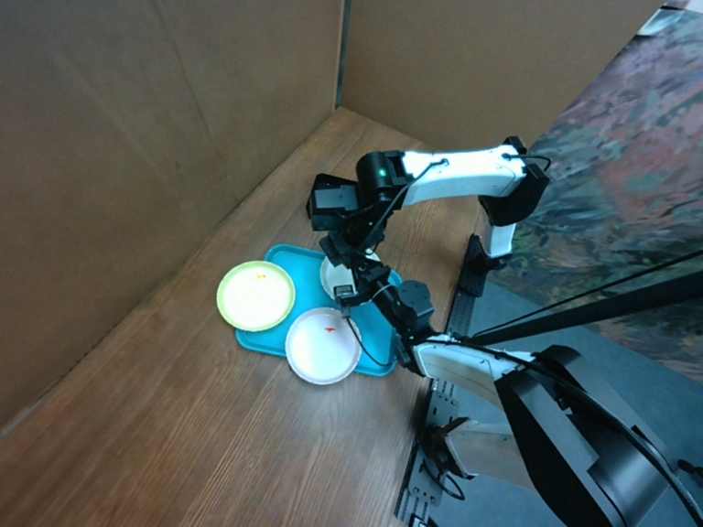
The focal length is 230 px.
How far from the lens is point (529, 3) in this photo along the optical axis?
64.3cm

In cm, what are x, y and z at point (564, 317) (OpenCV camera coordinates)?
(33.9, 8.5, 36.8)

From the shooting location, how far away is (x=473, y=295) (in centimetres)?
71.8

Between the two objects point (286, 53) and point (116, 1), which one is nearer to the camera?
point (116, 1)

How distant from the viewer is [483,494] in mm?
1099

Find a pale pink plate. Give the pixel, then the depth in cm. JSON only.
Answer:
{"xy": [334, 350], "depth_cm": 57.9}

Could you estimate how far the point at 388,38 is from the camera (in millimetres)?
828

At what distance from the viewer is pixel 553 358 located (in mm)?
232

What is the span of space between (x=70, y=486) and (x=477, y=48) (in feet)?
4.85

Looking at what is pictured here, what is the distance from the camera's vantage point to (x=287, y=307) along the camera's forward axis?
620mm

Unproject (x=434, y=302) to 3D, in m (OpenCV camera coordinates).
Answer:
(0.252, 0.118, 0.704)

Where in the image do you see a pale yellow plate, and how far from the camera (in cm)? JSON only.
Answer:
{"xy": [253, 295], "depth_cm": 60.7}

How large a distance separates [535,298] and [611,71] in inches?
51.57

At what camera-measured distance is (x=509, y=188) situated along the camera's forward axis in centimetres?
35.7

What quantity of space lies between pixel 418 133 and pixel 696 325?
70.44 inches

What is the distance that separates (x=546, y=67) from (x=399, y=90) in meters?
0.48

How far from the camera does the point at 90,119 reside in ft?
1.14

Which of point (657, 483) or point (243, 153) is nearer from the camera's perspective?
point (657, 483)

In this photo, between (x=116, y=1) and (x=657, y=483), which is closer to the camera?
(x=657, y=483)
